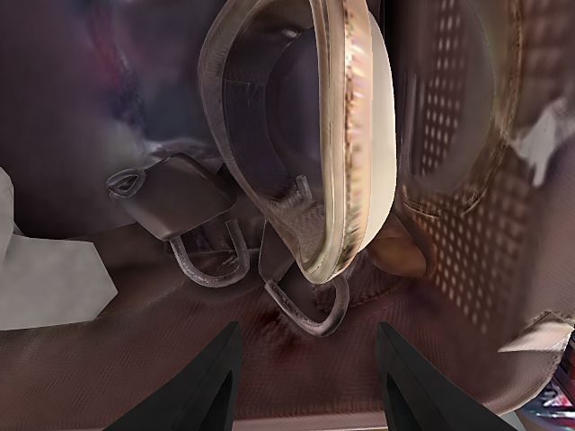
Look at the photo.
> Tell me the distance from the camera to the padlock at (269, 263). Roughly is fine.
About 0.16 metres.
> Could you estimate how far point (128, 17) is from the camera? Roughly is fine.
About 0.11 metres.
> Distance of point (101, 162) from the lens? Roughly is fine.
About 0.14 metres.
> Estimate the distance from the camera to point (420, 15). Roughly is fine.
About 0.11 metres.
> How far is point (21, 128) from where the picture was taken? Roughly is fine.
About 0.14 metres.
